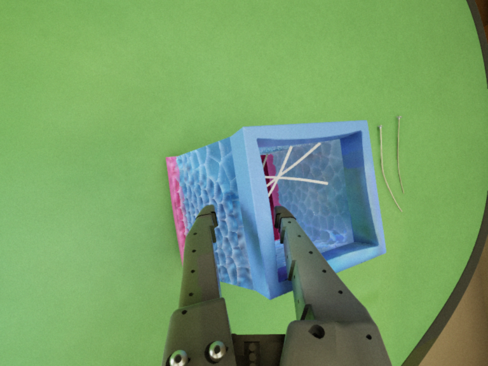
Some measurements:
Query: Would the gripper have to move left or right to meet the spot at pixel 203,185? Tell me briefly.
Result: Easy: left.
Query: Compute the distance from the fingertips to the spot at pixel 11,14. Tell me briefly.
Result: approx 27 centimeters
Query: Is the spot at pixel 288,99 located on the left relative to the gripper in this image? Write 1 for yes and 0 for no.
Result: 0
